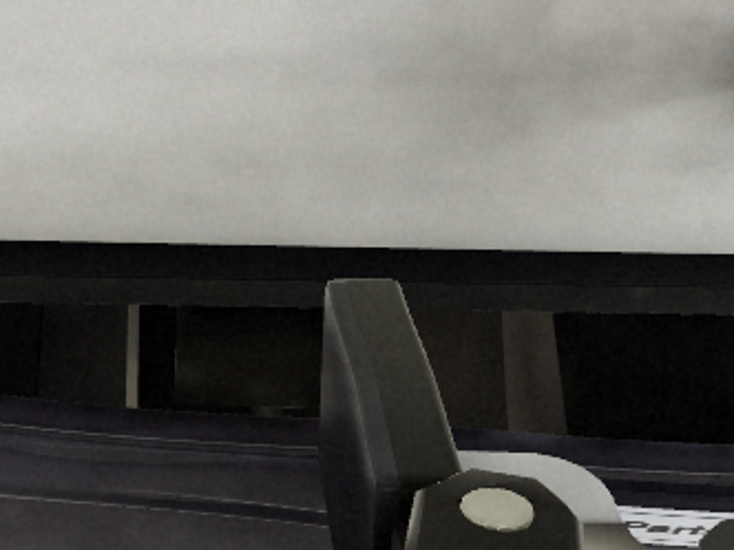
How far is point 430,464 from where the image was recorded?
0.380ft

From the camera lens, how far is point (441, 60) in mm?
203

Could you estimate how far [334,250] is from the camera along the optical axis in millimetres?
269

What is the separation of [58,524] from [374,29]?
21.7 cm

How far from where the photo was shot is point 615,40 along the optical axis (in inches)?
7.84

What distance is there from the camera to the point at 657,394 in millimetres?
486

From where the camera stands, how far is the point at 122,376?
51.6 cm

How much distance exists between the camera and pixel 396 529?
0.114 metres

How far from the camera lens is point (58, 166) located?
233mm

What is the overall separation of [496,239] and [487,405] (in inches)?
10.02

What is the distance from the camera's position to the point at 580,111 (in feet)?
0.718

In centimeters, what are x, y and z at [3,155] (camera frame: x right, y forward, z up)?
(-5.7, 22.8, 1.9)

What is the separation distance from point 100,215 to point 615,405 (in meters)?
0.267

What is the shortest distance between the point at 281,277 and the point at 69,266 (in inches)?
1.52

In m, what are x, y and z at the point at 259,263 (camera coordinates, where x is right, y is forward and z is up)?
(-0.019, 0.267, 0.002)

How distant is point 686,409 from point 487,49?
306 mm

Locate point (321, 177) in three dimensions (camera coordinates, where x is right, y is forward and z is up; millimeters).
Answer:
(-7, 239, 16)
